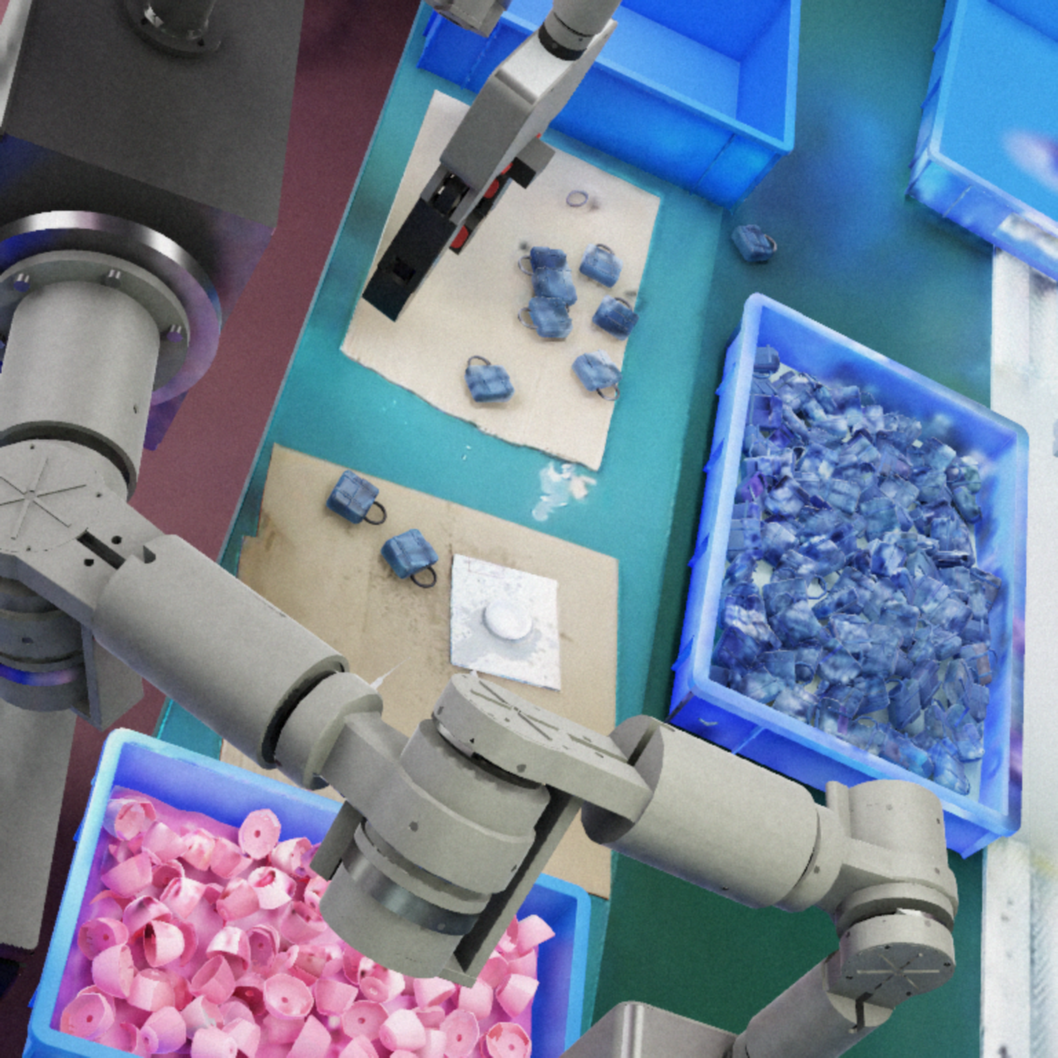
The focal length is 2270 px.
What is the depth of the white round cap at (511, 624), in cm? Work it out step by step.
True span ≈ 4.8 cm
Opposite edges: (487, 600), (526, 639)
Span in the image = √((526 - 487)² + (639 - 600)²) = 55 px
Depth = focal length × true span / span in the image = 2270 × 4.8 / 55 = 198.1 cm
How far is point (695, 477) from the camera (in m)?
2.275
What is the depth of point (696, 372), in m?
2.333
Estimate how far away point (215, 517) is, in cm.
288.9
